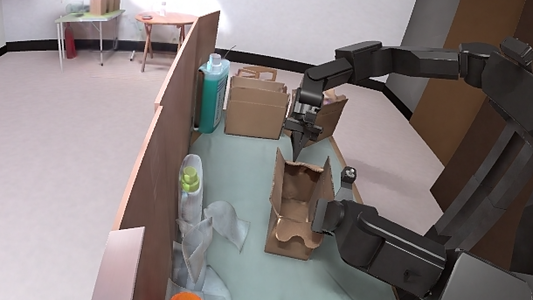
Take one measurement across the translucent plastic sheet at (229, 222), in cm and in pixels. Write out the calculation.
True span ≈ 12.9 cm
Opposite edges: (210, 203), (245, 238)
Apparent span = √((245 − 210)² + (238 − 203)²) = 49 px
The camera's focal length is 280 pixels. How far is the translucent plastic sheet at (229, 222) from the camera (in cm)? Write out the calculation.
Depth = focal length × true span / apparent span = 280 × 12.9 / 49 = 73.7 cm
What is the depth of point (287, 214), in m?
0.789
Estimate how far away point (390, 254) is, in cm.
34.3
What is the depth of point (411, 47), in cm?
72.6
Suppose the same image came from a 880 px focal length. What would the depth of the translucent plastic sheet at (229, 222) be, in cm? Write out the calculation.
Depth = focal length × true span / apparent span = 880 × 12.9 / 49 = 231.7 cm
